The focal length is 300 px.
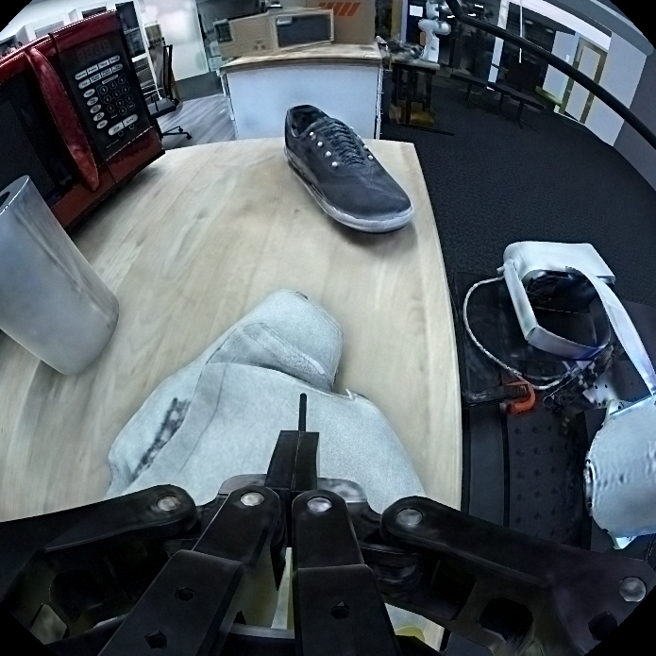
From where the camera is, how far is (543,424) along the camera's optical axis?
26.9 centimetres

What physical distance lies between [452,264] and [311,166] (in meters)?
1.295

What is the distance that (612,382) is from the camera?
0.283 m

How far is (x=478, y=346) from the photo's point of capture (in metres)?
0.323

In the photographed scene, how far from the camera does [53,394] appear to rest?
0.189 metres

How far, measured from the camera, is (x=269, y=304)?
0.627 ft

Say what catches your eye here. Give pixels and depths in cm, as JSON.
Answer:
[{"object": "dark grey shoe", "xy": [342, 162], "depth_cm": 25.3}, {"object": "silver metal cylinder", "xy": [42, 279], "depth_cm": 13.6}, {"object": "headset", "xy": [546, 265], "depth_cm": 29.2}]

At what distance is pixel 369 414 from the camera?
16.0 cm

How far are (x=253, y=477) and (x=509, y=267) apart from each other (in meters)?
0.380

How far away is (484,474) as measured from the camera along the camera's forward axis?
26.1cm

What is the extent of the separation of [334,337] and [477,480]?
23.0 cm

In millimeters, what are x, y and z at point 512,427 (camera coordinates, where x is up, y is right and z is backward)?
(-111, 204, -272)

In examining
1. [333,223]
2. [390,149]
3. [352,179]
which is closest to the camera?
[352,179]

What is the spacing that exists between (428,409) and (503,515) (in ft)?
0.641

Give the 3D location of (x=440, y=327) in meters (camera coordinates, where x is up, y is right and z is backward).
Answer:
(0.000, 0.089, -0.222)

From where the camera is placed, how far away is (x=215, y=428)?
152mm

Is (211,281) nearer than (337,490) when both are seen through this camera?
No

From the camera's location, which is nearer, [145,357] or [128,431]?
[128,431]
